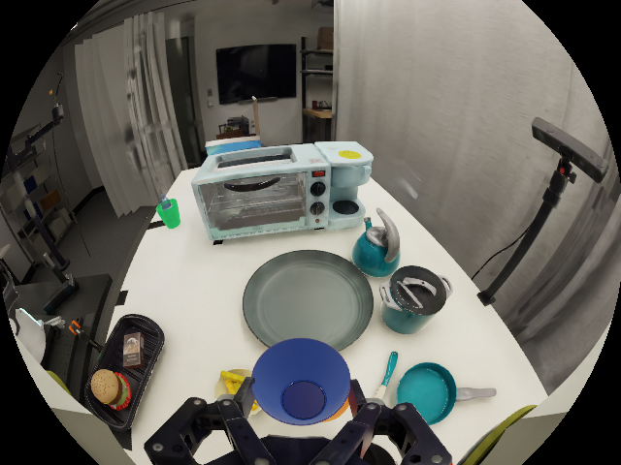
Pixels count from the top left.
Query: Could you estimate how far point (277, 421) is from the camera, in centimeters? A rough figure will do.
Result: around 24 cm
Query: Please tell me the depth of the light blue toaster oven near (299, 196) as seen from the camera. (in centimeters) A rough figure will do.
Result: around 50 cm
Query: Quick one: depth of the teal pot near (411, 323), in centimeters? A rough figure will do.
Result: around 32 cm
